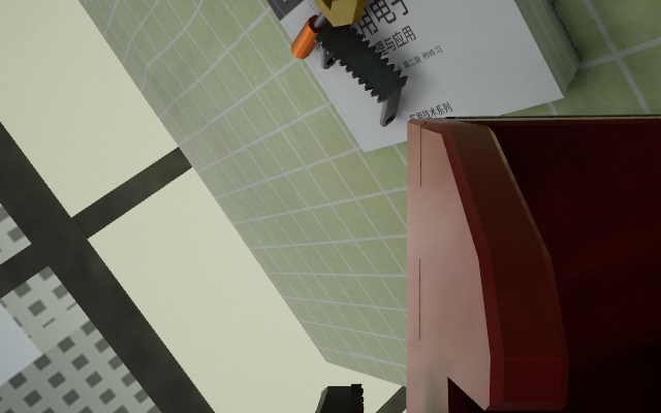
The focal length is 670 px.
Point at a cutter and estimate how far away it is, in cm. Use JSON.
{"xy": [357, 50], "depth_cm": 36.9}
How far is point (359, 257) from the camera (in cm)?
60.9
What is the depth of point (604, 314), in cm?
11.6
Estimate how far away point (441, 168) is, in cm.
8.9
